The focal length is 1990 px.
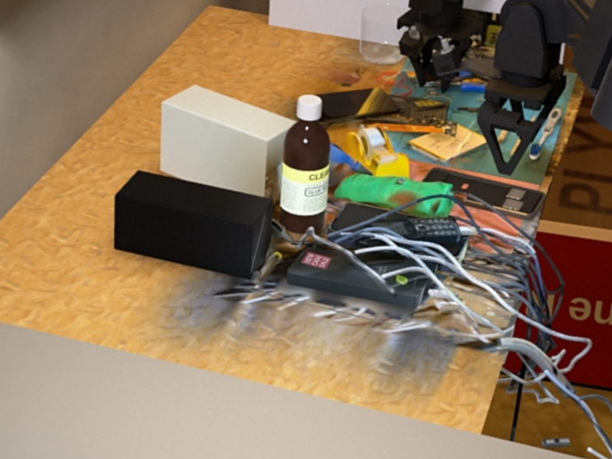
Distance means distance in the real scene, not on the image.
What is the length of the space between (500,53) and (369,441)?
0.459 metres

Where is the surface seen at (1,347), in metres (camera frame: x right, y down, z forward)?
(-0.319, 0.124, 2.086)

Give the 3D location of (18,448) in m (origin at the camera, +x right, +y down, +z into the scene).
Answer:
(-0.278, 0.213, 1.936)

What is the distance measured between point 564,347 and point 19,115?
1507 millimetres

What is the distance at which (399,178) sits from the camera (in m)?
2.423

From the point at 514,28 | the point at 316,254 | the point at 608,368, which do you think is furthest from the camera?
the point at 608,368

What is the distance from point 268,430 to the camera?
1985 mm

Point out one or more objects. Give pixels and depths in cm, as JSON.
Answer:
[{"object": "dark glossy phone cover", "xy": [371, 103], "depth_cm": 268.0}, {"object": "brown bottle", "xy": [303, 154], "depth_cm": 232.5}, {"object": "black rectangular box", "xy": [148, 214], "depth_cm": 228.6}]

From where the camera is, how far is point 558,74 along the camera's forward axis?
2.203 m

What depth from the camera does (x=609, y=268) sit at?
137.81 inches

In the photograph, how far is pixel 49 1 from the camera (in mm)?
2383

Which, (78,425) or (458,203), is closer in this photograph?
(78,425)

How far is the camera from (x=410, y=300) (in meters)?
2.246

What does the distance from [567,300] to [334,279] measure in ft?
4.444

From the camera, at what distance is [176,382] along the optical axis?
2049 millimetres

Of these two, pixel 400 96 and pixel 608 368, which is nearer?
pixel 400 96

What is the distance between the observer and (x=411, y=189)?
2412 millimetres

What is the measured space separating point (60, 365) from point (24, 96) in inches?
17.09
